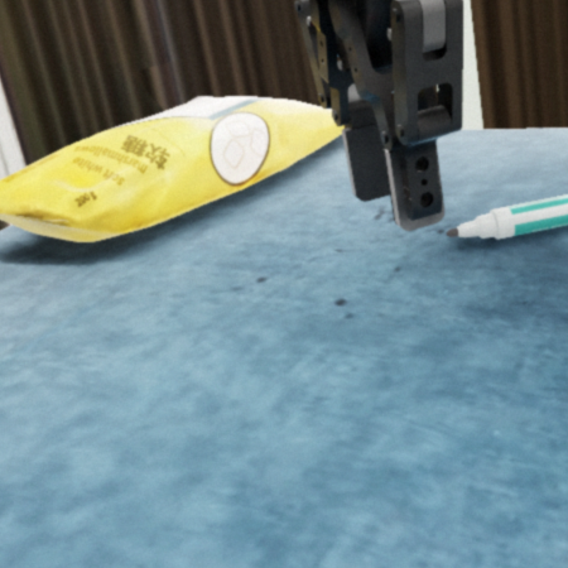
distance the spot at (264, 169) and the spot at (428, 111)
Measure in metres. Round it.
0.31 metres.

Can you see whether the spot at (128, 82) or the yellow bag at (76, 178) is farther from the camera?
The spot at (128, 82).

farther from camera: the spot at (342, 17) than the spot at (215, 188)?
No.

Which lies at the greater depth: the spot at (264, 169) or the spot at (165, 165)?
The spot at (264, 169).

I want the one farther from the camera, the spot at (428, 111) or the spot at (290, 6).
The spot at (290, 6).

